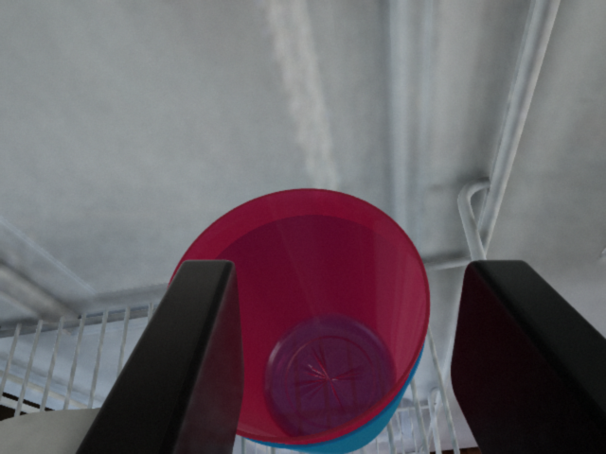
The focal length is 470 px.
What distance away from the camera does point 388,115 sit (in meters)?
0.177

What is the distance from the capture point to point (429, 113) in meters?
0.164

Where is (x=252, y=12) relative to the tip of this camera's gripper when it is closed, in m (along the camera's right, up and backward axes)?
(-0.021, 0.074, -0.063)

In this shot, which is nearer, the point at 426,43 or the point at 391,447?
the point at 426,43

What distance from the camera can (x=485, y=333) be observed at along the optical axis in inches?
2.29

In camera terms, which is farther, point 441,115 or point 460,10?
point 441,115

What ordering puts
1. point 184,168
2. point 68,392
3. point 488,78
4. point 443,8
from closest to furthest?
point 443,8 → point 488,78 → point 184,168 → point 68,392

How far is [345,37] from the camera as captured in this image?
0.147 meters

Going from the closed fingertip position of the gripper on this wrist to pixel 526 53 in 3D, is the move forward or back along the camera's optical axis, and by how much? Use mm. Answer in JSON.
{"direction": "forward", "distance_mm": 46}

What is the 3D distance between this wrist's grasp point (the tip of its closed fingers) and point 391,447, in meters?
0.156

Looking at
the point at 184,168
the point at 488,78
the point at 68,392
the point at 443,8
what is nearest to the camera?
the point at 443,8

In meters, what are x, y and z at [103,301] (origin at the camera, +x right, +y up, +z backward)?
(-0.119, -0.044, -0.284)

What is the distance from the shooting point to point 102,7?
128mm

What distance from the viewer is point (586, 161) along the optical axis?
0.193 meters

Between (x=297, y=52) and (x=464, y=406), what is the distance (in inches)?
4.57

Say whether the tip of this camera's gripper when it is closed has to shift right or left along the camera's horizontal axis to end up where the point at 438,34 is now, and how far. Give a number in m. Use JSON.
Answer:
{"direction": "right", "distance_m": 0.033}

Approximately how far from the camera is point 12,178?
7.11 inches

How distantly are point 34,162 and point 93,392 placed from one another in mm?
124

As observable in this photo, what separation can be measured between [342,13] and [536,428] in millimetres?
127

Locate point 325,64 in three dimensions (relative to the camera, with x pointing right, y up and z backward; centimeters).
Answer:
(0.7, 5.3, -15.5)

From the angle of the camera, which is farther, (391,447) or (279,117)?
(391,447)

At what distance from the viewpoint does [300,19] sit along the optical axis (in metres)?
0.139

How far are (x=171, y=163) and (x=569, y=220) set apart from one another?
18.8 cm

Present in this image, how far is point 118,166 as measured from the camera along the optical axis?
7.08 inches

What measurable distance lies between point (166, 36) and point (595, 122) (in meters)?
0.153

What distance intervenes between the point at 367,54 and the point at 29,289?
0.220m

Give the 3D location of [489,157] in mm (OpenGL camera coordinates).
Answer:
(73, 27, -187)
